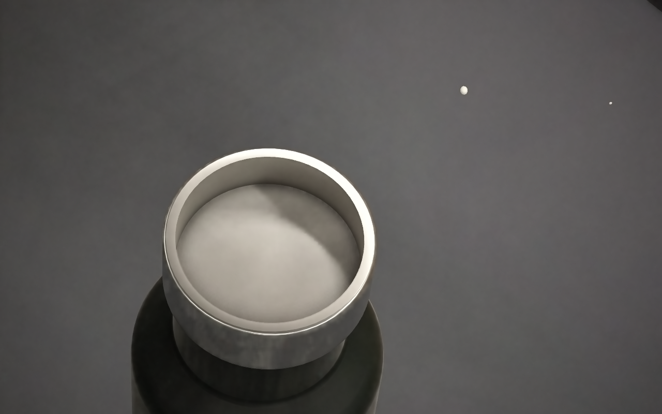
* **viewer distance to the spot at pixel x=630, y=372:** 36.9 inches
* **the spot at pixel x=501, y=43 depth from viewpoint:** 39.8 inches
* **estimated depth of the spot at pixel x=409, y=361:** 36.8 inches
* **depth reading for the spot at pixel x=337, y=48:** 39.5 inches
* **the spot at pixel x=178, y=27 depth from viewpoint:** 39.5 inches
* **depth to the spot at pixel x=505, y=375:** 36.8 inches
